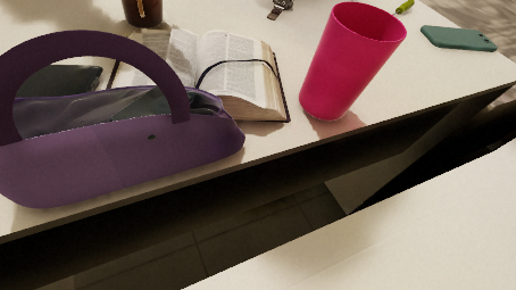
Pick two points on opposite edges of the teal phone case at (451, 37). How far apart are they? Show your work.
True size ≈ 15.7 cm
Edges: (424, 35), (492, 41)
Size in pixels = sqrt((492 - 424)^2 + (41 - 35)^2) = 68 px
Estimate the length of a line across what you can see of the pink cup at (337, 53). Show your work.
True size ≈ 8.0 cm
Edges: (319, 39), (371, 80)
Size in pixels = sqrt((371 - 319)^2 + (80 - 39)^2) = 66 px
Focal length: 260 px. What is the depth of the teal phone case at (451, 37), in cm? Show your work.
Depth = focal length * true size / size in pixels = 260 * 15.7 / 68 = 60.0 cm
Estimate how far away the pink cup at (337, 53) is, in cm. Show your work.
Depth = focal length * true size / size in pixels = 260 * 8.0 / 66 = 31.5 cm
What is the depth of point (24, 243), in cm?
35.1
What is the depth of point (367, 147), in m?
0.627
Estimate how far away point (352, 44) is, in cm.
28.4
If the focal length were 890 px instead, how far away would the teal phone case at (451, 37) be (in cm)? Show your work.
Depth = focal length * true size / size in pixels = 890 * 15.7 / 68 = 205.5 cm
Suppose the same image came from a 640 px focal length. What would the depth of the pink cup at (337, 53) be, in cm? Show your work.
Depth = focal length * true size / size in pixels = 640 * 8.0 / 66 = 77.6 cm
